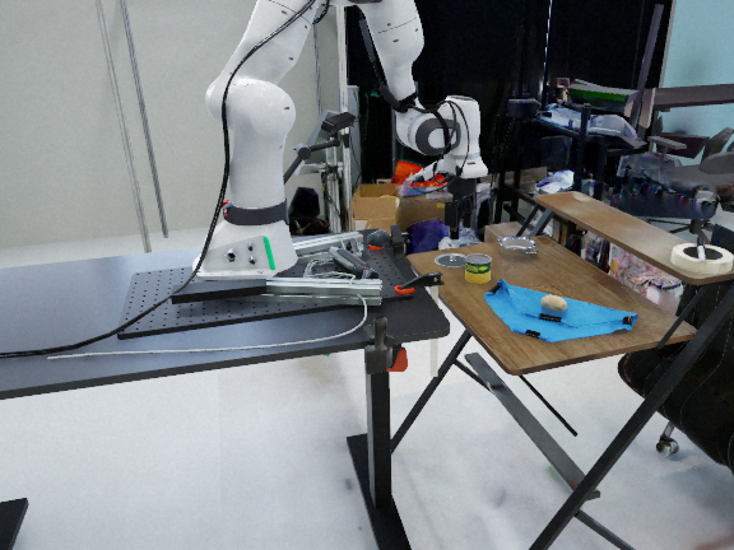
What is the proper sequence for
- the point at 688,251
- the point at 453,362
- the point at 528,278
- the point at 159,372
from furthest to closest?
the point at 453,362, the point at 528,278, the point at 688,251, the point at 159,372

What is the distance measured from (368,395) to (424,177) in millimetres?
568

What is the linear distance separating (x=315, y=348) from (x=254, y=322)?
167mm

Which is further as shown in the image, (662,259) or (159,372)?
(662,259)

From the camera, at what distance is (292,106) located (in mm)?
1146

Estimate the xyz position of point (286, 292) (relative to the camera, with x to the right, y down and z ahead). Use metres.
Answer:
(-0.167, 0.036, 1.271)

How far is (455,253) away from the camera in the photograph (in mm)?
1688

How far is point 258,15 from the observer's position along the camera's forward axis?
1158 millimetres

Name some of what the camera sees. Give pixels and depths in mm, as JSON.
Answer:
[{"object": "cream masking tape roll", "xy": [687, 255], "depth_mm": 1245}, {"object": "blue cloth", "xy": [519, 310], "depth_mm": 1359}]

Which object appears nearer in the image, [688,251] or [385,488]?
[688,251]

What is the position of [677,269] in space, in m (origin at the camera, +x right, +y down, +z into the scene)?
(0.642, -0.012, 1.240)

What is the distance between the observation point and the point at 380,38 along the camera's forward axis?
4.248 ft

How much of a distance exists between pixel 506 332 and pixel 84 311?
2.924ft

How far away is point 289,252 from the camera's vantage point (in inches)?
52.07

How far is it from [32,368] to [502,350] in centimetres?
87.6

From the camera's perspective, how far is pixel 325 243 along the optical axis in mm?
1475

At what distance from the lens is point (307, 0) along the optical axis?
1.161m

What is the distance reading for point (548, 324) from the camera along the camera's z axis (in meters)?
1.309
